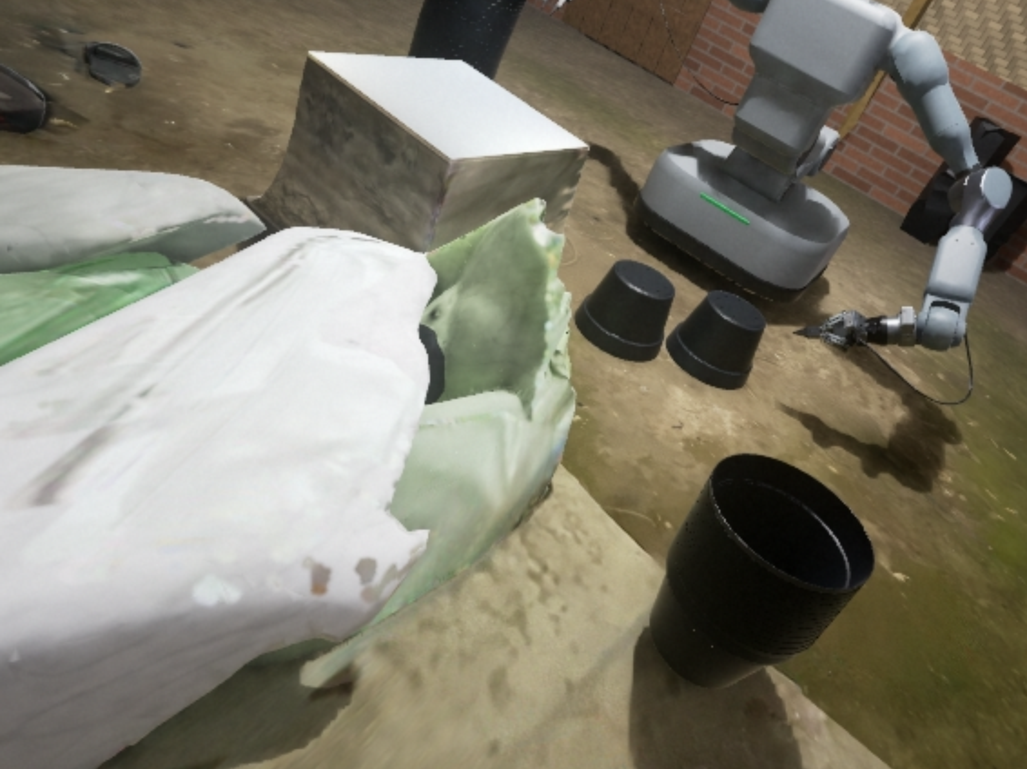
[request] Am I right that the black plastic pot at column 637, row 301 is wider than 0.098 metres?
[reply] Yes.
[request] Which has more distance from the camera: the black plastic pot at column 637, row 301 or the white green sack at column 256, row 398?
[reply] black plastic pot
